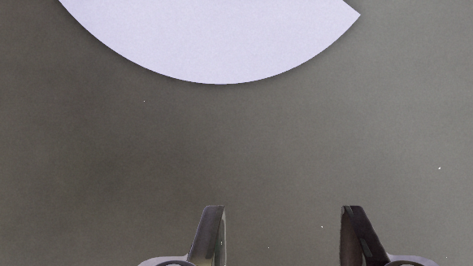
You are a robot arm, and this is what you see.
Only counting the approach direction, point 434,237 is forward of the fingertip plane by 24.9 cm.
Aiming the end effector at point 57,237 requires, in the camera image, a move down.
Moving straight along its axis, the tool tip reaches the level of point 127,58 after 19.9 cm.
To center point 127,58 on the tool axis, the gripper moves 10.3 cm to the left and 4.1 cm up.
